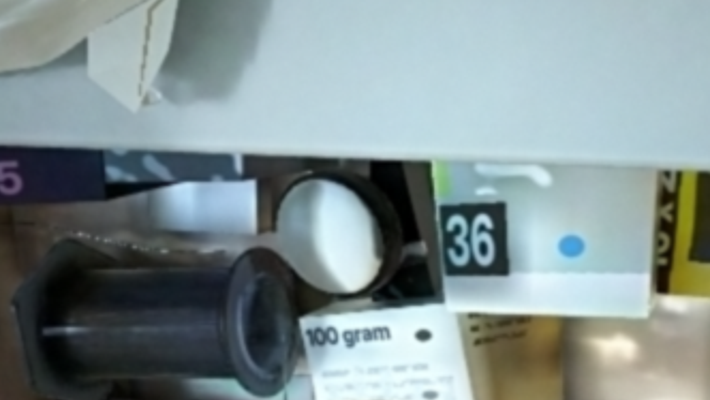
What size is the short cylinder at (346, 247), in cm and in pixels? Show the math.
True size ≈ 6.6 cm
Edge pixels: (310, 173), (369, 292)
Apparent size = √((369 - 310)² + (292 - 173)²) = 133 px
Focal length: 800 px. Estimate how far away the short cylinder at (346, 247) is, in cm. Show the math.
Depth = focal length × true size / apparent size = 800 × 6.6 / 133 = 39.7 cm
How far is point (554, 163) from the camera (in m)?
0.205
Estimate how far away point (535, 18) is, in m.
0.196
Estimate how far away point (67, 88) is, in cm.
24.8
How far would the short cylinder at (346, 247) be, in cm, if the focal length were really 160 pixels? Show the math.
Depth = focal length × true size / apparent size = 160 × 6.6 / 133 = 7.9 cm
